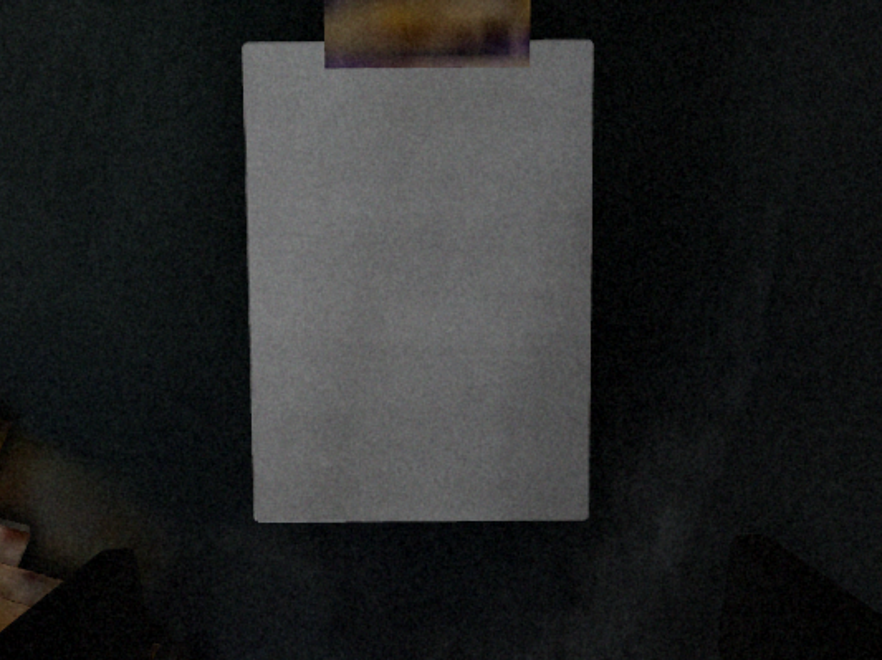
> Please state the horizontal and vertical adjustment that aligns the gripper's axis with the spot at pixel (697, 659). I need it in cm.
3.4 centimetres to the right, then 3.4 centimetres down.
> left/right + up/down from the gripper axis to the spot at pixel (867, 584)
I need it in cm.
5.5 centimetres to the right, then 2.5 centimetres down.
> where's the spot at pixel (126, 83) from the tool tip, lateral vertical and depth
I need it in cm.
3.6 centimetres to the left, then 3.2 centimetres up, then 5.4 centimetres forward.
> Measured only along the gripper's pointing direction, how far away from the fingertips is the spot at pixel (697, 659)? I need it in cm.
2.4 centimetres.
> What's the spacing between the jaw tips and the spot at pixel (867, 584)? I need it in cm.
6.7 centimetres.
